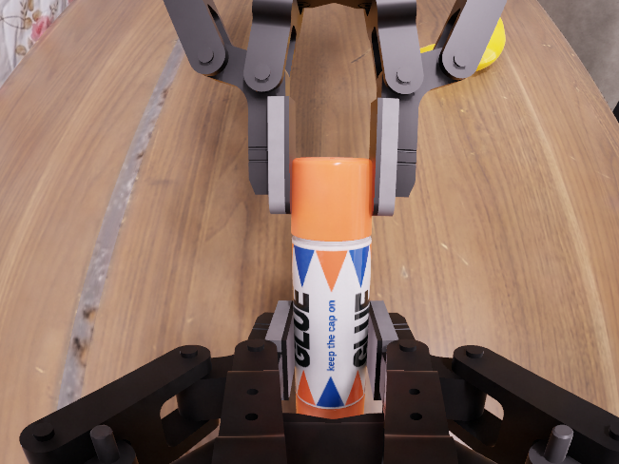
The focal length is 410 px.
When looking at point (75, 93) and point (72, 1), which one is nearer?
point (75, 93)

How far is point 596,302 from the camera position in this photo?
23.7cm

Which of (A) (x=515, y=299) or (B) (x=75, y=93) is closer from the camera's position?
(A) (x=515, y=299)

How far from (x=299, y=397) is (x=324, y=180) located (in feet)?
0.267

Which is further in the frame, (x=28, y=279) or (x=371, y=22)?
(x=28, y=279)

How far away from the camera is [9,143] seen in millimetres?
350

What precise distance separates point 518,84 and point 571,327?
254 mm

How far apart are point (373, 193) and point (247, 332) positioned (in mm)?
148

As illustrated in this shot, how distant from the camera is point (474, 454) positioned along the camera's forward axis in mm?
67

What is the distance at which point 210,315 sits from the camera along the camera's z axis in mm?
249

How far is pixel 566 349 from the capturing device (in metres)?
0.223

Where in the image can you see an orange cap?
(316, 192)

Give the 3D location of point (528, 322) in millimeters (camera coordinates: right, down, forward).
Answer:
(141, 60, 235)

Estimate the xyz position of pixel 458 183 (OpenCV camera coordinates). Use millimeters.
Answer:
(113, -37, 296)

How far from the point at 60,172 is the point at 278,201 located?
0.293 metres

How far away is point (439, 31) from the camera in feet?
1.348

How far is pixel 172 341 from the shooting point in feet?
0.788

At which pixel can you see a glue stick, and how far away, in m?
(343, 344), 0.133 m

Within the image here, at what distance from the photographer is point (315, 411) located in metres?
0.140
